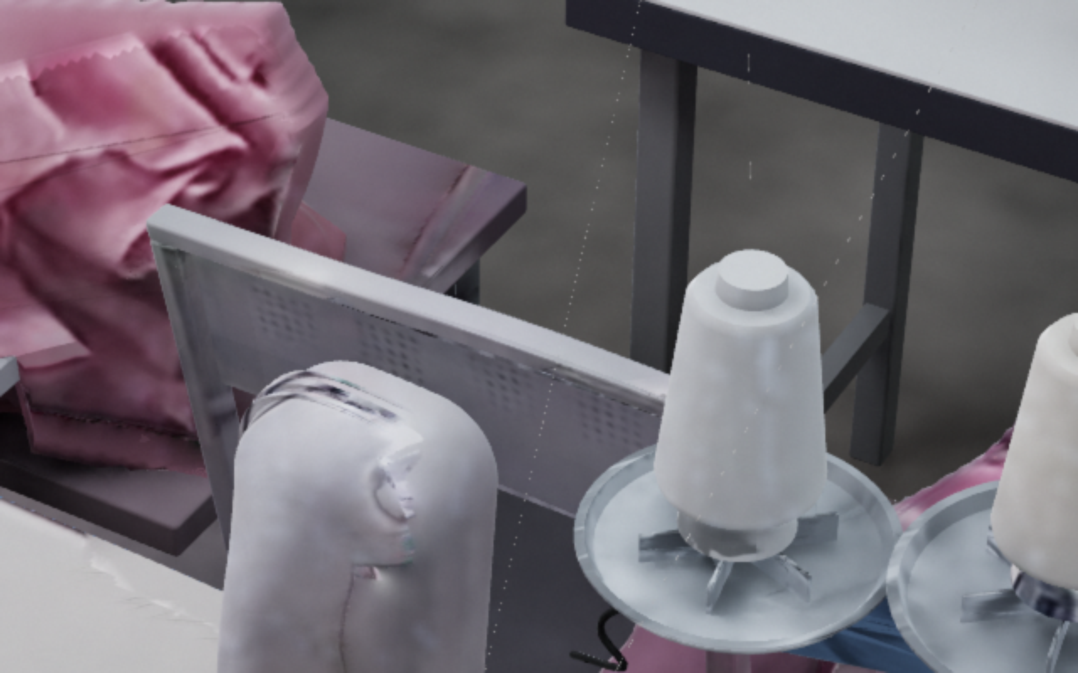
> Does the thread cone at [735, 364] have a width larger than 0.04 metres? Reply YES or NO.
YES
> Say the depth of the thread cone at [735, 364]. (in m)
approximately 1.21 metres
